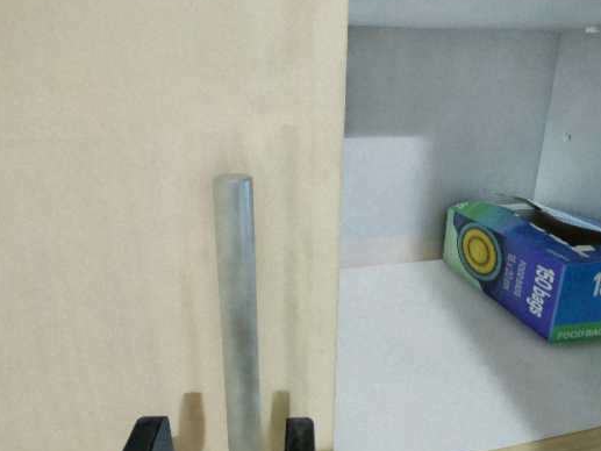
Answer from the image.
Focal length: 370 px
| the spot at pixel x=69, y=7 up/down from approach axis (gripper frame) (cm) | up: 11 |
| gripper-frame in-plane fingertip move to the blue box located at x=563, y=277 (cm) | right: 25, down: 6 |
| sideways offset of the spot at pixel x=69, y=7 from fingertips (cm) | left: 5 |
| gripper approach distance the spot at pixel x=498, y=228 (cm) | 31 |
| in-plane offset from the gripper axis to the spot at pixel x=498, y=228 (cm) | right: 24, down: 5 |
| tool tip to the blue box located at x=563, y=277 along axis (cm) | 21 |
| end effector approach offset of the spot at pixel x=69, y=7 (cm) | 5 |
